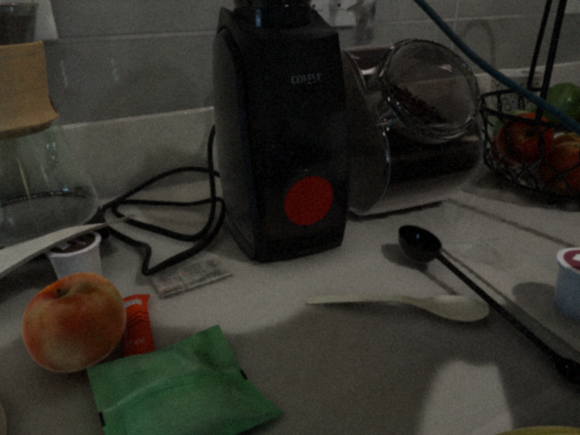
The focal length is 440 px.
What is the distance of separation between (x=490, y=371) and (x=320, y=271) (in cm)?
17.3

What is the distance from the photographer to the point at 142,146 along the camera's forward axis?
0.605 meters

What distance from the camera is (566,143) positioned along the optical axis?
0.557 meters

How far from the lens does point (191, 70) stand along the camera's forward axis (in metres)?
0.613

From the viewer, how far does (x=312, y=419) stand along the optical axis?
11.07 inches

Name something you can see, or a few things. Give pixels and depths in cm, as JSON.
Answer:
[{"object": "red apple", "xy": [51, 331], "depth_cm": 28.3}, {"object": "coffee maker", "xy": [2, 74], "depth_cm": 38.2}, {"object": "black coffee grinder", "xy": [302, 163], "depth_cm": 40.1}, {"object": "black measuring spoon", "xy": [418, 242], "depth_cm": 46.6}, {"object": "green packet", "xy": [162, 430], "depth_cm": 25.2}]

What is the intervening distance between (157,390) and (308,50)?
291 millimetres

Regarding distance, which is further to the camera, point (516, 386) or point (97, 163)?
point (97, 163)

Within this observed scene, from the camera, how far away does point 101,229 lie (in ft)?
1.561

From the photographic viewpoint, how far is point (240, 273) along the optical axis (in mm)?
434

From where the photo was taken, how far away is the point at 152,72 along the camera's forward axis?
58.9cm

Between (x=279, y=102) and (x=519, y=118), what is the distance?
330mm

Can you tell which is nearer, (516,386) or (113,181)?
(516,386)

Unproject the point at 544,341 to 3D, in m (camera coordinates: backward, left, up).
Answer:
(-0.346, -0.195, -0.095)

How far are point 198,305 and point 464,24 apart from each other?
2.401 feet

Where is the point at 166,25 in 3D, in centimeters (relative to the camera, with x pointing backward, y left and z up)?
(-57.7, 16.3, 25.1)

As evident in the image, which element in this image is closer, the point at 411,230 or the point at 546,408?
the point at 546,408

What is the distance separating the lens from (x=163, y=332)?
35.5cm
